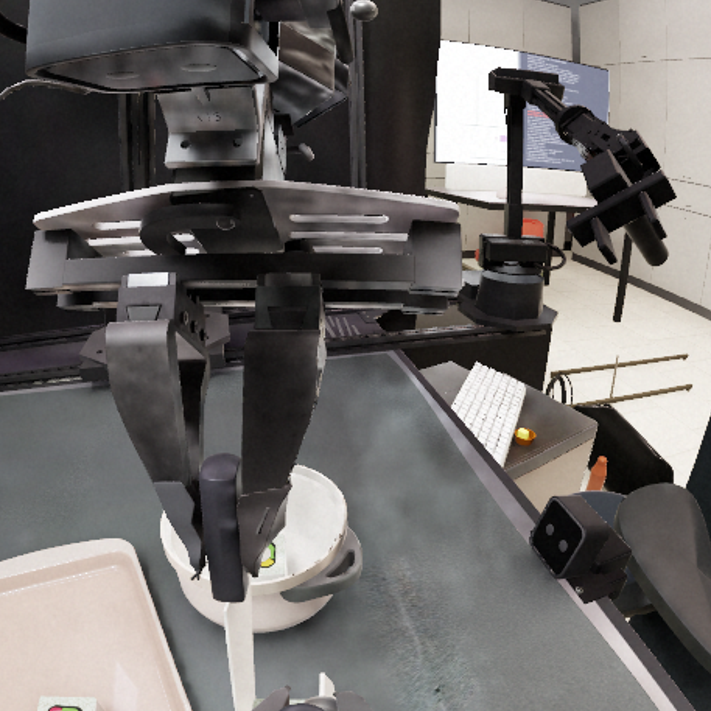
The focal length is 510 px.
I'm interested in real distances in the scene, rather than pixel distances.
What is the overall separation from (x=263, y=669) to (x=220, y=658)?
0.03 metres

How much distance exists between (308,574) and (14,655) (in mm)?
204

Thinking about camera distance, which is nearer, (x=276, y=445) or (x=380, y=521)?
(x=276, y=445)

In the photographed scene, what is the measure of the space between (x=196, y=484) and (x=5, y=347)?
0.76 m

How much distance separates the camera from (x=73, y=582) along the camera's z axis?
0.998ft

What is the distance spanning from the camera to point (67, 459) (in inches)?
17.66

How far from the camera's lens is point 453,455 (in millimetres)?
472

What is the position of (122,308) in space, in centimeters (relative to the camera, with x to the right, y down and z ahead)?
(-7.1, -1.5, 14.6)

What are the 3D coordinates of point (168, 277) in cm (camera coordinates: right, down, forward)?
(-5.7, -2.4, 15.0)

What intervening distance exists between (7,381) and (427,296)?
0.63 metres

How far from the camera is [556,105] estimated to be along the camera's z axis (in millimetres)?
526

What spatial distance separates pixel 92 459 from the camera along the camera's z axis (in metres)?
0.45

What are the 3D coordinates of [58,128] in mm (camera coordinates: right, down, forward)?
(-461, -360, 659)

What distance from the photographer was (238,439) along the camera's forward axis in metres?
0.49

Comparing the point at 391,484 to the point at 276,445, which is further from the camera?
the point at 391,484

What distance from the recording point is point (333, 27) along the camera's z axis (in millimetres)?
93

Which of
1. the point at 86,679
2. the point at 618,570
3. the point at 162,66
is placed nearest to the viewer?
the point at 162,66

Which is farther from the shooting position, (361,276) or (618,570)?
(618,570)

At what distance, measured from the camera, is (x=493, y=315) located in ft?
2.49

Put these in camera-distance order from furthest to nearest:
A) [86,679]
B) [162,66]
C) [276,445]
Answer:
[86,679]
[276,445]
[162,66]

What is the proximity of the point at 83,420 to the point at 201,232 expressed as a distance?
0.45 metres

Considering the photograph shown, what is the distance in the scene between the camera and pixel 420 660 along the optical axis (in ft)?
0.88

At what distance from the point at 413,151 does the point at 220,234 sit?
0.78 m
